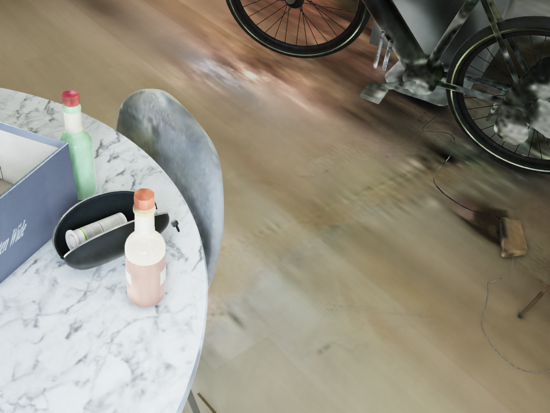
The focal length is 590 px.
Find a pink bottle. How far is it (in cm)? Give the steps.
Location: (149, 286)
Opposite edges: (125, 255), (165, 255)
Span in pixels = 165 − 125 = 40 px
Actual span ≈ 4.9 cm
Distance from the camera = focal length × actual span ÷ span in pixels = 590 × 4.9 ÷ 40 = 72.3 cm
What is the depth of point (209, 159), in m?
0.957
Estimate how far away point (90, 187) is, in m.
0.912
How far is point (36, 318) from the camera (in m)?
0.744
